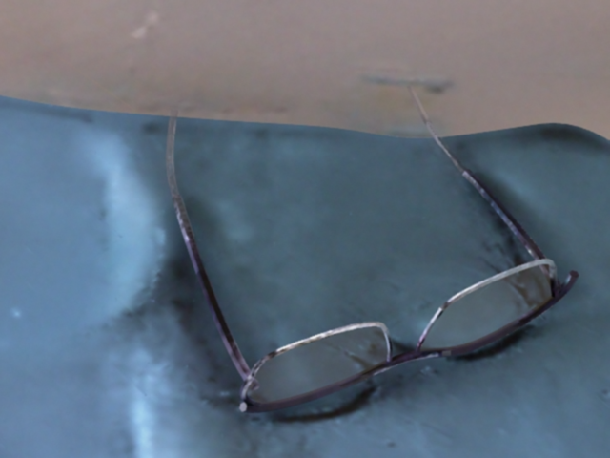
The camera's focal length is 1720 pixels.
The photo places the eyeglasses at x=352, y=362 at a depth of 665 mm.
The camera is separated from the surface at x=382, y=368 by 674 mm.
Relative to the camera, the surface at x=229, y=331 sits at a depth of 669 mm.
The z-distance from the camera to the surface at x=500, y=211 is 723 mm.
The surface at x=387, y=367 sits 674 mm from the camera.
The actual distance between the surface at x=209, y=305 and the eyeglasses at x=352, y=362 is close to 62 mm.
